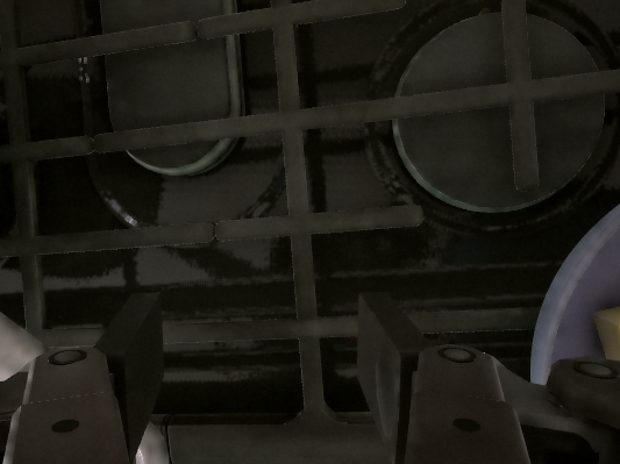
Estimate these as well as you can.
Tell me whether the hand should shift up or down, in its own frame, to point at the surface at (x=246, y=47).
up
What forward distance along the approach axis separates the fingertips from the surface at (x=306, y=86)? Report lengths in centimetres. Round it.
21 centimetres
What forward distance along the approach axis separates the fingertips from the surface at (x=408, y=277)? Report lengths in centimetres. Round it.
18 centimetres
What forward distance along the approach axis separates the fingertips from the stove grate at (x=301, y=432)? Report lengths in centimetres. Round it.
12 centimetres
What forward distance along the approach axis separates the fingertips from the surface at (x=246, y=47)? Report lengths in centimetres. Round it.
22 centimetres
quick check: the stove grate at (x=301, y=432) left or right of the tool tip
right
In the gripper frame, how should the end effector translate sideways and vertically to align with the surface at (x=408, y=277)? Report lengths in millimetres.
88 millimetres to the right, 34 millimetres down
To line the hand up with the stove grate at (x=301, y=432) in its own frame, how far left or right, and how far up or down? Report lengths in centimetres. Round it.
2 centimetres to the right, 10 centimetres down
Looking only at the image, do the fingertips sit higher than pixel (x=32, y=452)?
yes
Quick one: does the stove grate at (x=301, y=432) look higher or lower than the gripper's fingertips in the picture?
lower
